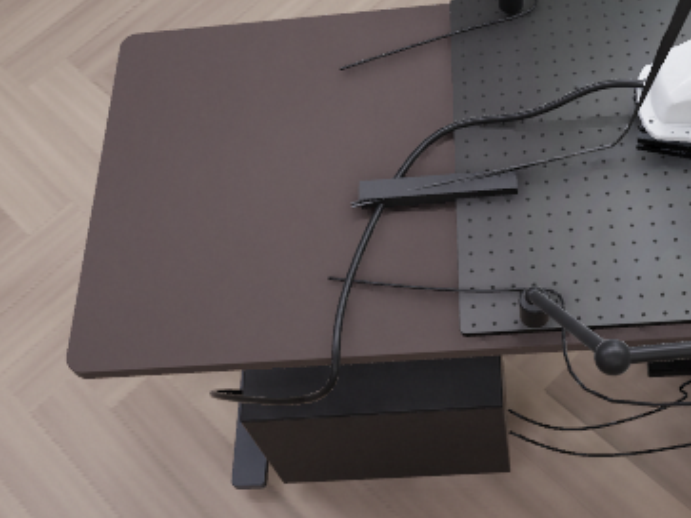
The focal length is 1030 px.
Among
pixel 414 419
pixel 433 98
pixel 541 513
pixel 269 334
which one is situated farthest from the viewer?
pixel 541 513

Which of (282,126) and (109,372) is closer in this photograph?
(109,372)

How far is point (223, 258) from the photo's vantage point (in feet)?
5.33

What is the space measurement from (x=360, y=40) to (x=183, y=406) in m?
1.01

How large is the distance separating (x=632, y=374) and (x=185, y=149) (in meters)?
1.11

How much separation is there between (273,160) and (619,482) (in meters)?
1.02

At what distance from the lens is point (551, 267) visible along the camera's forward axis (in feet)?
4.92

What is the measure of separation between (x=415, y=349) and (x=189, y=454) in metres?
1.01

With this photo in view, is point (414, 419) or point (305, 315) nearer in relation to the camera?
point (305, 315)

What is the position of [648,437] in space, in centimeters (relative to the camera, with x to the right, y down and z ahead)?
(64.5, 37.9, 215.3)

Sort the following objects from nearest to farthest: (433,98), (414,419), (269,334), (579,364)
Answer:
1. (269,334)
2. (433,98)
3. (414,419)
4. (579,364)

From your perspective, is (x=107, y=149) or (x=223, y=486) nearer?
(x=107, y=149)

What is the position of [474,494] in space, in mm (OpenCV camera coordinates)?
(274, 499, 2158)

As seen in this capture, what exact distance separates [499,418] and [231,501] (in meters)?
0.69

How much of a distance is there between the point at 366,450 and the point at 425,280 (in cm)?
61.0

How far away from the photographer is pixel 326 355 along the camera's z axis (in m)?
1.50

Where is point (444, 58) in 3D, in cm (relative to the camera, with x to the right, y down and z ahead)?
(16.8, -34.0, 175.8)

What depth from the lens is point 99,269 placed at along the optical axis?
1656 mm

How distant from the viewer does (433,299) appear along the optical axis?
1.52 meters

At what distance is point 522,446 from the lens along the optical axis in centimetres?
219.3

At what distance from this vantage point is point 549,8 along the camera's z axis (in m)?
1.76

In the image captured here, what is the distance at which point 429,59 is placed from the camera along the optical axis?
1761mm

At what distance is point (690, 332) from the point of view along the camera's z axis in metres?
1.42
